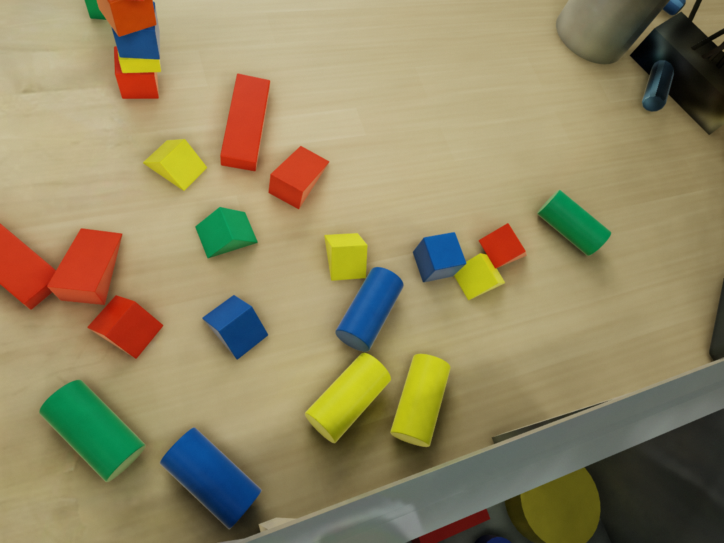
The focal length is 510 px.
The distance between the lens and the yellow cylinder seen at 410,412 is 14.1 inches.
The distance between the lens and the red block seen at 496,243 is 17.5 inches.
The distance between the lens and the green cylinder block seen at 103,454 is 12.0 inches.
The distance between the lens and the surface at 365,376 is 14.1 inches.
